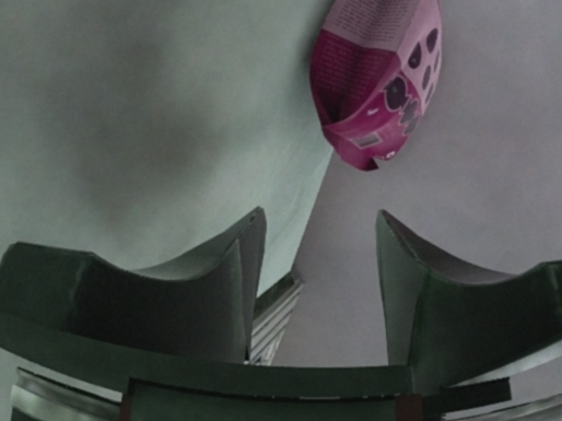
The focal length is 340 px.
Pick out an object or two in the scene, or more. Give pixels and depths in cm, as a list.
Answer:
- purple candy bag [363, 39]: 17.7 cm

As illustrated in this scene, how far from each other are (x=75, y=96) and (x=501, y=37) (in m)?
0.350

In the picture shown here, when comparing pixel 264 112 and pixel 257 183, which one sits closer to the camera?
pixel 264 112

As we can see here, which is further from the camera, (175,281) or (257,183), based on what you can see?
(257,183)

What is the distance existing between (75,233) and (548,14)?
40.4cm

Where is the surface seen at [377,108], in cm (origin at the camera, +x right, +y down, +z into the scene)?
(5.5, -5.8, 18.3)

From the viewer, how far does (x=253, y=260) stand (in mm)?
137

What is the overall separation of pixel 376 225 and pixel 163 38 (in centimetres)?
11.7

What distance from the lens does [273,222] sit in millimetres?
258

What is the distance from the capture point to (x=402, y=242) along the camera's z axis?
102 millimetres

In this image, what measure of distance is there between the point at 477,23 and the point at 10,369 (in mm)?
416

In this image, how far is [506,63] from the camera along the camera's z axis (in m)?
0.257

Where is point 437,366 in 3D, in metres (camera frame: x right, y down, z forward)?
(0.037, 0.039, 0.071)

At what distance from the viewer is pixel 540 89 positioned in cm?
24.6

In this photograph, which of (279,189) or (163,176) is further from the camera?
(279,189)

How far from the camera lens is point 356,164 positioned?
10.50 inches

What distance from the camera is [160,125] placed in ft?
0.379

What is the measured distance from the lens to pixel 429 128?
0.310m
